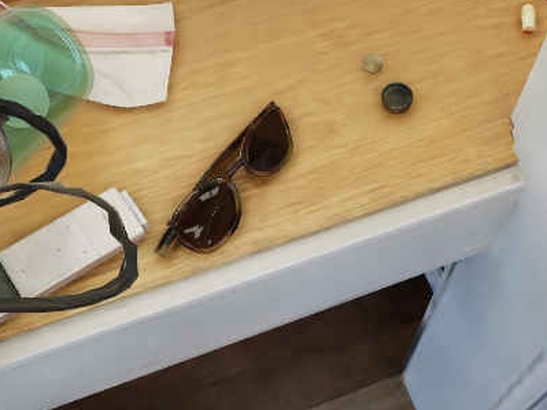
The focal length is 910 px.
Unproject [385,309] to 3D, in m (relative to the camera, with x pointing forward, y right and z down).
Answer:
(1.419, 0.177, 0.164)

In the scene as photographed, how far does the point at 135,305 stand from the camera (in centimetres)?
66.1

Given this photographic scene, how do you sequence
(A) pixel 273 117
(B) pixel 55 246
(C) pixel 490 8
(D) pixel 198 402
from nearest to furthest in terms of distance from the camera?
1. (B) pixel 55 246
2. (A) pixel 273 117
3. (C) pixel 490 8
4. (D) pixel 198 402

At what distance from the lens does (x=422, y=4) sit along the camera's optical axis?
768 millimetres

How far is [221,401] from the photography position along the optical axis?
1.360 metres

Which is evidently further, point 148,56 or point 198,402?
point 198,402

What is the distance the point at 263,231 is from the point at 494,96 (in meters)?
0.222

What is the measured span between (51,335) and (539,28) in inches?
18.31

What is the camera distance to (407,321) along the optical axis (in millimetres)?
1410

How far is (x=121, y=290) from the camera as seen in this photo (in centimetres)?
27.5

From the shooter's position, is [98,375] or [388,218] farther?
[98,375]

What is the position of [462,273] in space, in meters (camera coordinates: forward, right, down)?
(0.932, 0.197, 0.072)

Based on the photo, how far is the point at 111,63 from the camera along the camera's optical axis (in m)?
0.728

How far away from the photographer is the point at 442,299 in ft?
3.431

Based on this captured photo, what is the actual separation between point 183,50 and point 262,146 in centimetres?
12.0

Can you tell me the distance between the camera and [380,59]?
74.1 cm

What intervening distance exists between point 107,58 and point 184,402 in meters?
0.752
